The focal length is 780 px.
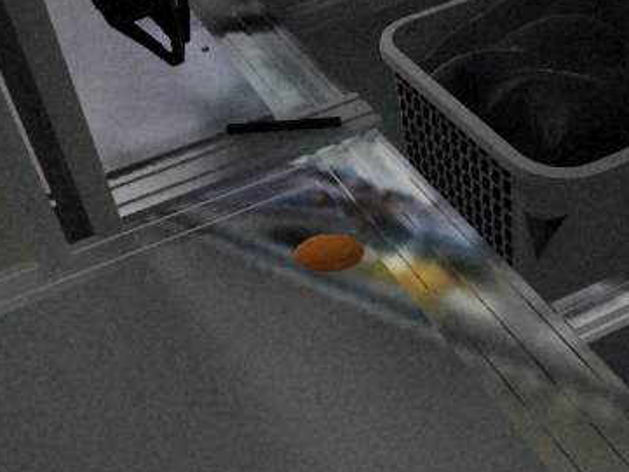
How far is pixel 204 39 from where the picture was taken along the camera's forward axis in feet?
3.133

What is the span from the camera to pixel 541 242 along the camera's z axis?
84.1 cm

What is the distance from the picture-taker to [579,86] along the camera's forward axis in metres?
0.815

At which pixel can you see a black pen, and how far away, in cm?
(284, 126), 80.2 cm

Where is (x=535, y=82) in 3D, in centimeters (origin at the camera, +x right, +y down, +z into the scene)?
(22.7, -15.8, 81.5)

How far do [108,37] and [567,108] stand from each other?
1.839ft

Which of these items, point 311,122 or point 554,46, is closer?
point 311,122

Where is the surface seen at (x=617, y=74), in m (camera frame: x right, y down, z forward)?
(0.326, -0.175, 0.860)

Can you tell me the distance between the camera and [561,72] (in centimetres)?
84.1

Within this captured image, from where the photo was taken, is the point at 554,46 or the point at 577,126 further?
the point at 554,46

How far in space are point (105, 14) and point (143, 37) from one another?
0.140ft

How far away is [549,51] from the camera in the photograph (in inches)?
34.82

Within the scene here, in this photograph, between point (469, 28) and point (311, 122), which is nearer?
point (311, 122)

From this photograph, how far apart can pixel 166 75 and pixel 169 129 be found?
0.109 metres

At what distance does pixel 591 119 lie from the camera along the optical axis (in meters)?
0.798

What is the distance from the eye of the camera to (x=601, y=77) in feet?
2.798

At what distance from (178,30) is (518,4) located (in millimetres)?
461

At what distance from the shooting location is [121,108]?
0.862 m
